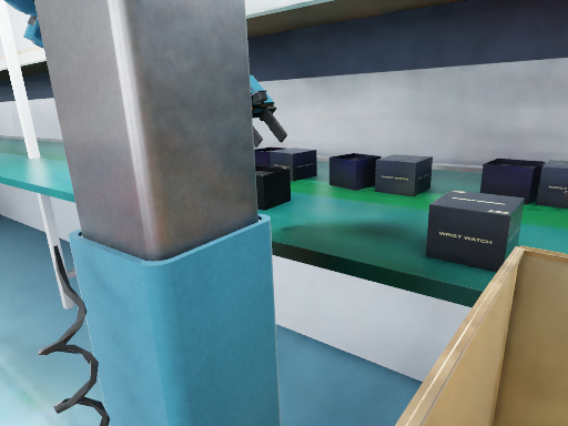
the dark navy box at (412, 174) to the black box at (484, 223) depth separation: 34.4 centimeters
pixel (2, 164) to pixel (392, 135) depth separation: 37.9 centimeters
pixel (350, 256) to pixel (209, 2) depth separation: 23.4 centimeters
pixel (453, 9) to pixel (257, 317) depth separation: 58.5 centimeters
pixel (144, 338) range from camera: 30.4 centimeters
